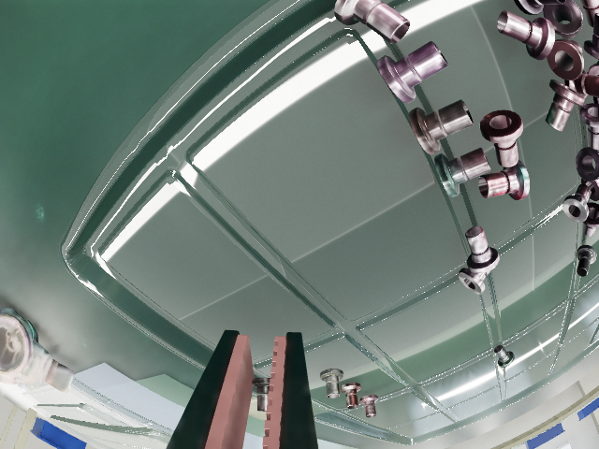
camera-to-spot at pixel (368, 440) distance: 7 inches
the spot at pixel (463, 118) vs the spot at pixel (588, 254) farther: the spot at pixel (588, 254)
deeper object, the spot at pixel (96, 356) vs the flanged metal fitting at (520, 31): the spot at pixel (96, 356)
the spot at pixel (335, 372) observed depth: 4 inches
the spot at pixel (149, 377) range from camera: 5 inches
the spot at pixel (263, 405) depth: 3 inches
